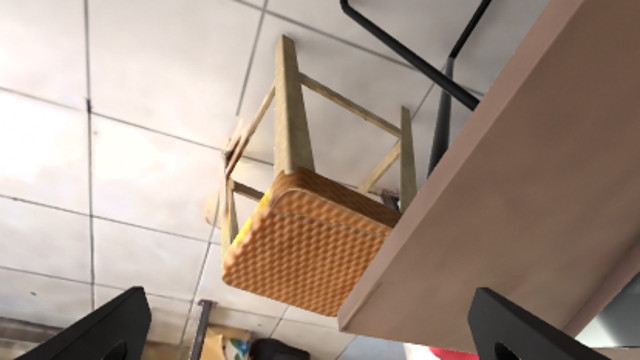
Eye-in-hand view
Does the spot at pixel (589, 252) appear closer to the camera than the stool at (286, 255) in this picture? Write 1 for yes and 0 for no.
1

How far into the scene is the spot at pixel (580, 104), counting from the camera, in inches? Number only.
5.6

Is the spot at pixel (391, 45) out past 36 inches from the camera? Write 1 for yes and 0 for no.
0

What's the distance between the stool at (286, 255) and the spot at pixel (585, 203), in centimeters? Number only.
46.7

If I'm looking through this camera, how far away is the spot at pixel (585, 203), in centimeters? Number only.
17.7

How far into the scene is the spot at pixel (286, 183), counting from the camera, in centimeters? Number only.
50.2

